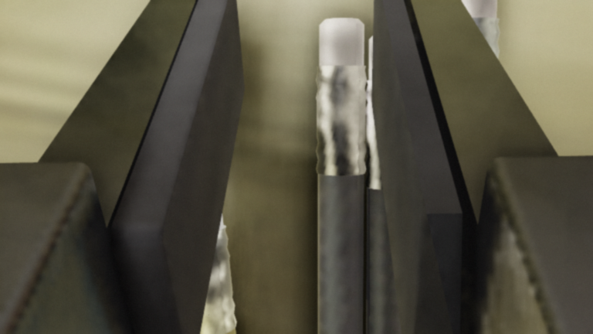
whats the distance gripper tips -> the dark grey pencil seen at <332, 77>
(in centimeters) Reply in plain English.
Straight-line range from the fingertips to the dark grey pencil seen at <332, 77>: 2.0 cm.
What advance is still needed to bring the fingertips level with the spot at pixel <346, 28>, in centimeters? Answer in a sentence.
Along the gripper's pointing direction, the spot at pixel <346, 28> lies ahead of the fingertips by 1.9 cm.
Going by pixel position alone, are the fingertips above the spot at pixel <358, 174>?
Yes.
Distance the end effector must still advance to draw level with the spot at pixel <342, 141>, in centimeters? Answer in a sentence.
The gripper's remaining advance to be level with the spot at pixel <342, 141> is 1.0 cm.
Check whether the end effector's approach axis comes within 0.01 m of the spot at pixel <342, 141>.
No.
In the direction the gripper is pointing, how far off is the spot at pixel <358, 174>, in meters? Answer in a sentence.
To be level with the spot at pixel <358, 174>, the gripper must still advance 0.009 m.
